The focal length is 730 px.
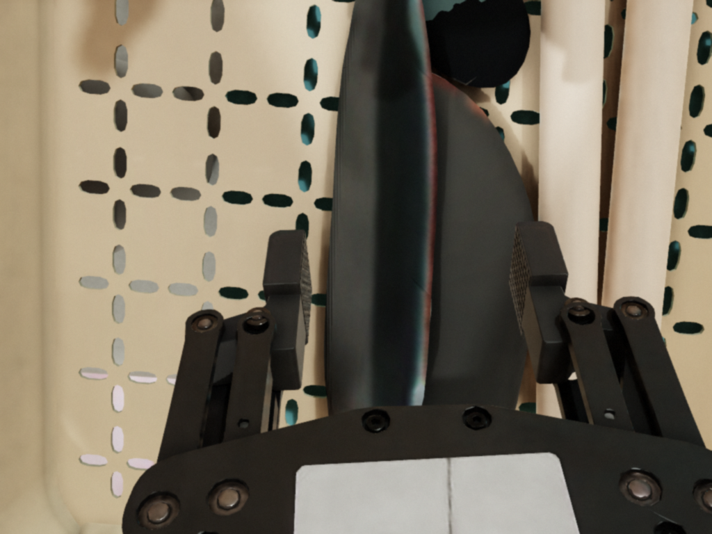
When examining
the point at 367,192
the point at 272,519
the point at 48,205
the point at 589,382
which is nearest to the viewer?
the point at 272,519

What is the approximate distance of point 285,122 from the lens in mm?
243

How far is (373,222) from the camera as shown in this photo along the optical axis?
225 mm

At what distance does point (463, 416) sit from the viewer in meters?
0.119

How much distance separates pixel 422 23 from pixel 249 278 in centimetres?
10.1

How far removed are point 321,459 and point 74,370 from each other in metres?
0.177

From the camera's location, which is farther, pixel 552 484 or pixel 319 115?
pixel 319 115

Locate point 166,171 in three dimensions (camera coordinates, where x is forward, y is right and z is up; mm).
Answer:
(248, -64, 32)

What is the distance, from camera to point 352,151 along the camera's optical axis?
8.85 inches

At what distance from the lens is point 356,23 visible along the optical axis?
0.225 m

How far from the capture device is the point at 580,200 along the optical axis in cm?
22.6

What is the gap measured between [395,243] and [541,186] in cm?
5.1

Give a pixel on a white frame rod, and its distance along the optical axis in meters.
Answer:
(656,59), 0.218 meters

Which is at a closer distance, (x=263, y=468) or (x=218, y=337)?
(x=263, y=468)

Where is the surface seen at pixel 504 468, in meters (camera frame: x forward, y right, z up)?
(0.110, 0.022, -0.030)

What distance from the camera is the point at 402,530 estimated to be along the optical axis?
10.3cm

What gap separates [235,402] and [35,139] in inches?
6.19

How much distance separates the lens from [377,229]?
225mm
